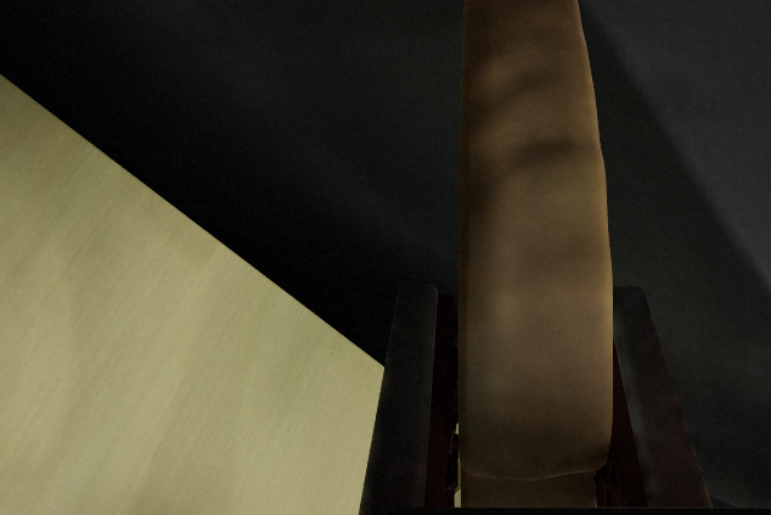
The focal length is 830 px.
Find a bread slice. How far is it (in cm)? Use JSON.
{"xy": [524, 138], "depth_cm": 9.9}
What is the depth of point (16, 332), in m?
0.32
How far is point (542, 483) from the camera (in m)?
0.10
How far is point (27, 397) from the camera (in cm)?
32.0
